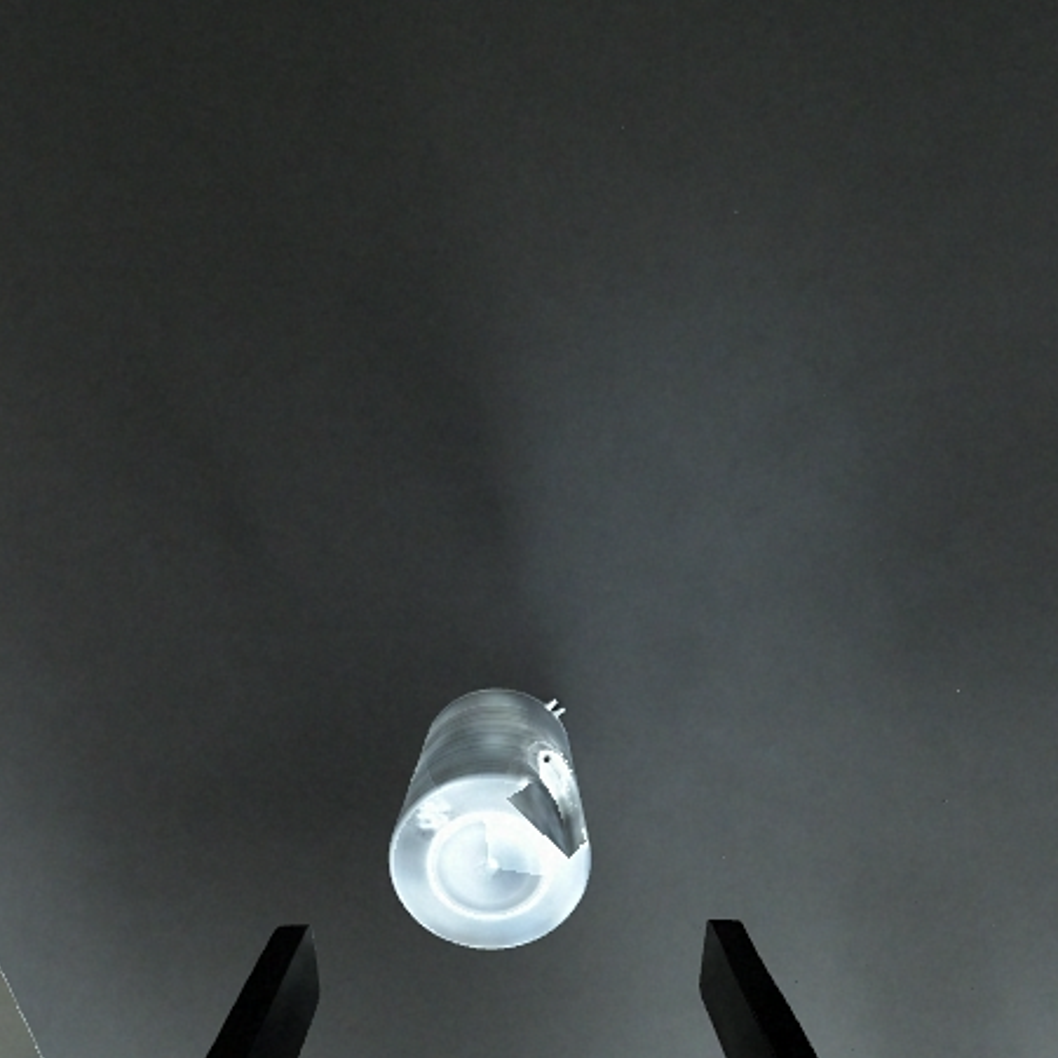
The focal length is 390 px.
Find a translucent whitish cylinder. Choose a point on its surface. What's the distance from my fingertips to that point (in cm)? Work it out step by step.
Where the fingertips would meet: at (512, 894), depth ≈ 9.9 cm
Translucent whitish cylinder: at (514, 880), depth ≈ 11.0 cm
Forward = object depth − fingertip depth = 11.0 − 9.9 = 1.1 cm
Right of the fingertips ≈ 0.1 cm
Down from the fingertips ≈ 0.5 cm
Total distance = √(forward² + right² + down²) = √(1.1² + 0.1² + 0.5²) = 1.2 cm
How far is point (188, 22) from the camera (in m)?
0.118
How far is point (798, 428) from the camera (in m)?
0.137
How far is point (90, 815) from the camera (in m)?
0.163
